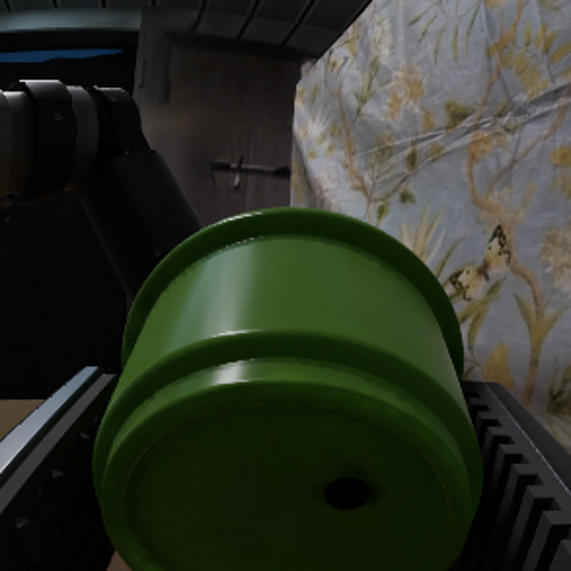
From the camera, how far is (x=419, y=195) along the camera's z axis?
0.623 m

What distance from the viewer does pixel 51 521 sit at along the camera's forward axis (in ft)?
0.143

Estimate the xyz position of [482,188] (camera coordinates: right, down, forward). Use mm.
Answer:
(207, -112, 517)

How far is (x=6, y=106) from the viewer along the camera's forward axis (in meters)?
0.197

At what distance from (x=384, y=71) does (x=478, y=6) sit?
0.710 feet

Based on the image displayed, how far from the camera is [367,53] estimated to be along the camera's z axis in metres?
0.803

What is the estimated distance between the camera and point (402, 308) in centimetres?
5.2

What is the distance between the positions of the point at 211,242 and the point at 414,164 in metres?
0.629

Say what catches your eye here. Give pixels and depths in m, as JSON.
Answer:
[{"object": "green cup", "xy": [320, 394], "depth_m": 0.038}]

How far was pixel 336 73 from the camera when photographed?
0.920 meters

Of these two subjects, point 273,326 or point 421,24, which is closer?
point 273,326

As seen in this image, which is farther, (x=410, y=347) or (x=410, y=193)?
(x=410, y=193)

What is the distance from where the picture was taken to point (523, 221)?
451 millimetres

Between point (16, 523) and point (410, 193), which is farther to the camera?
point (410, 193)

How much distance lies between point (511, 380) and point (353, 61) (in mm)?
656

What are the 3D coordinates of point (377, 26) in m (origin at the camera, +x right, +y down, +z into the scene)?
(0.141, -0.442, 0.778)

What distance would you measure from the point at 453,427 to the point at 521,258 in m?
0.451

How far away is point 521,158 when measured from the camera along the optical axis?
46.9 centimetres
